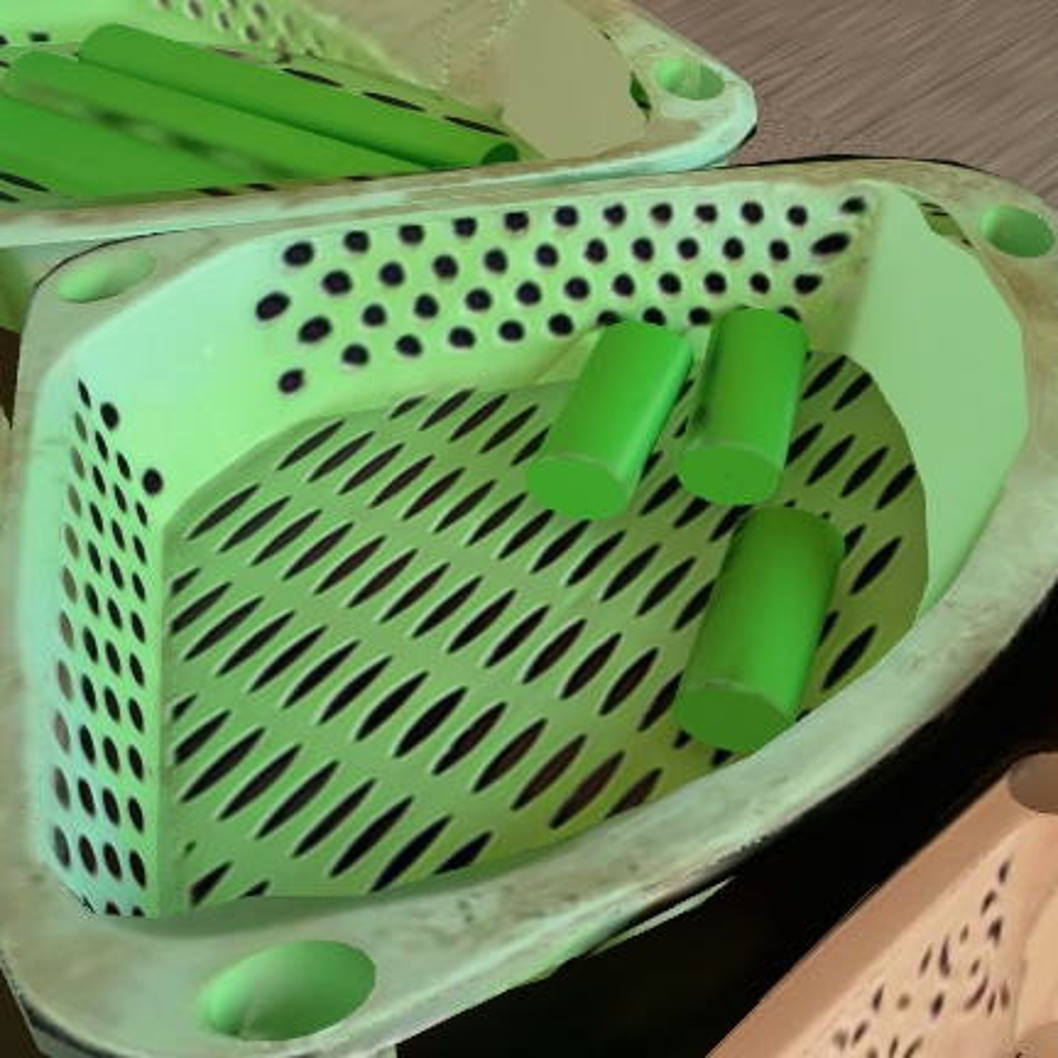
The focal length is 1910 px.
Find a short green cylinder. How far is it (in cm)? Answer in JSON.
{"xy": [723, 682], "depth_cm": 47.4}
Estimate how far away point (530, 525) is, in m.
0.555
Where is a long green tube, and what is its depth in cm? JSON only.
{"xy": [108, 172], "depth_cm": 67.5}
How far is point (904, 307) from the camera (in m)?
0.604
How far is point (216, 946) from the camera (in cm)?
36.4
